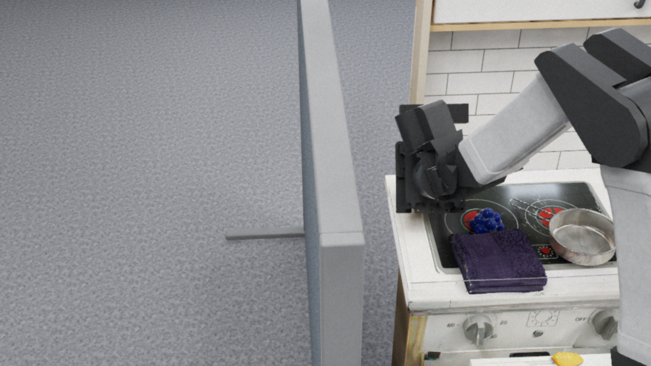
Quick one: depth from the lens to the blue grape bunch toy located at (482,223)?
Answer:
106 cm
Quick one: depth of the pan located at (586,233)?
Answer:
106 cm
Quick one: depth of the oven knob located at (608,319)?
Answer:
100 cm
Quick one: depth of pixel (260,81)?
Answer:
275 cm
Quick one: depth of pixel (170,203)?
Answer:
216 cm
